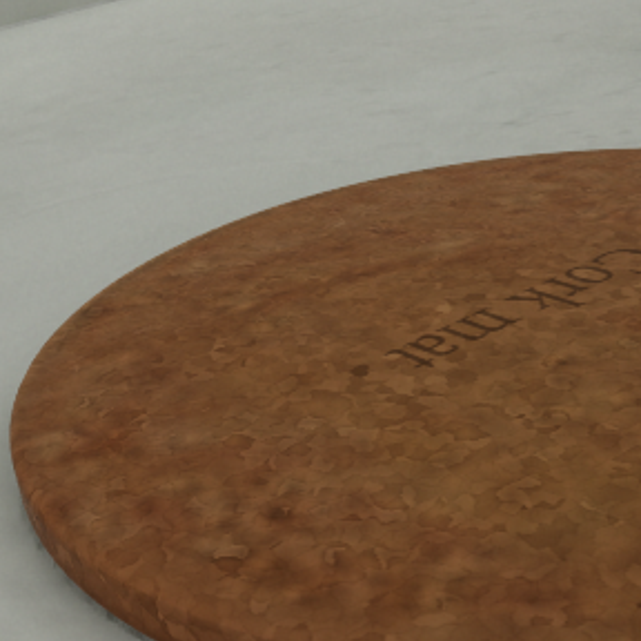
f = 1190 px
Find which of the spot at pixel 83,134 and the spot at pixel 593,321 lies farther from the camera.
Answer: The spot at pixel 83,134 is deeper.
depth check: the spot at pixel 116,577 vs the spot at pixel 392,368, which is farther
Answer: The spot at pixel 392,368.
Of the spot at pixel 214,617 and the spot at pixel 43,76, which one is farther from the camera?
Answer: The spot at pixel 43,76 is further away.
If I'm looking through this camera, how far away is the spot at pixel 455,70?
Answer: That's 0.424 meters.
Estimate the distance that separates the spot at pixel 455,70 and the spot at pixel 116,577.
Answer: 0.309 meters
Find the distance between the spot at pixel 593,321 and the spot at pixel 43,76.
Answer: It comes to 0.392 meters.
